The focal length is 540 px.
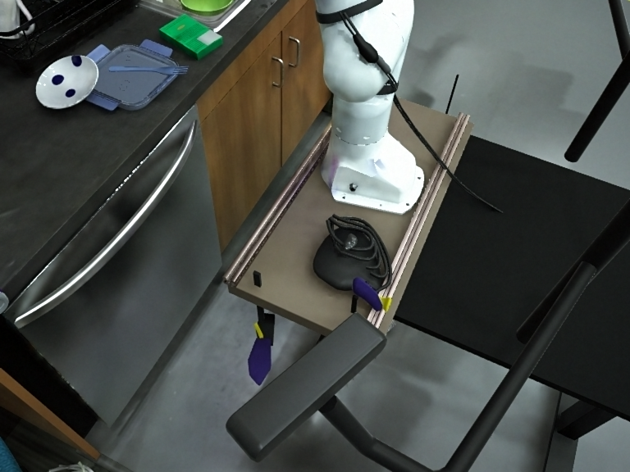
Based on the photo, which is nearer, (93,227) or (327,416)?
(327,416)

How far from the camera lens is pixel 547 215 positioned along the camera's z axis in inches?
46.26

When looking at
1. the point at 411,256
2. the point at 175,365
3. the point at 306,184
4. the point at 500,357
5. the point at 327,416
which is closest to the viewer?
the point at 327,416

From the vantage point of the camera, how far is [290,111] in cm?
190.0

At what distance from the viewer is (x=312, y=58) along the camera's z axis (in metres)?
1.901

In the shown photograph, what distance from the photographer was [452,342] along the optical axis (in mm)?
1001

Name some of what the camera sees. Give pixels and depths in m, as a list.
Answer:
- green box (188, 43): 1.241 m
- blue fork (164, 70): 1.186 m
- dishwasher door (107, 331): 1.248 m
- white plate (66, 91): 1.137 m

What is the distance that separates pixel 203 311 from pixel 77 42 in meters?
0.934

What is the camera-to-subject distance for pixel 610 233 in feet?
2.199

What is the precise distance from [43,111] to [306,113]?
1.109 metres

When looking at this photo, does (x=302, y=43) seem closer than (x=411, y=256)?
No

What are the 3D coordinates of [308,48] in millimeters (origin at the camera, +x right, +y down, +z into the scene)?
(-23, -631, 1819)

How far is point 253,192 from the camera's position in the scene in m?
1.869

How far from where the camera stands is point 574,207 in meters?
1.192

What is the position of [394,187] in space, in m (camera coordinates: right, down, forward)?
(0.159, -0.098, 1.081)

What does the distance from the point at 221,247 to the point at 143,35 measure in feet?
2.387

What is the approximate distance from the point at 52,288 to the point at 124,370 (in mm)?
489

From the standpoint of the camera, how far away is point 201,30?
1267 millimetres
